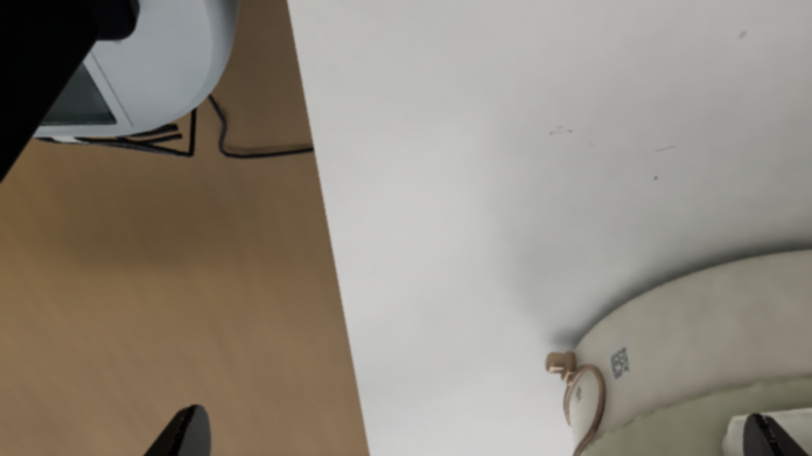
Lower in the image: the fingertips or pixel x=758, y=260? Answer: the fingertips
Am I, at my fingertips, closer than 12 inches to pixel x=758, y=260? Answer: no
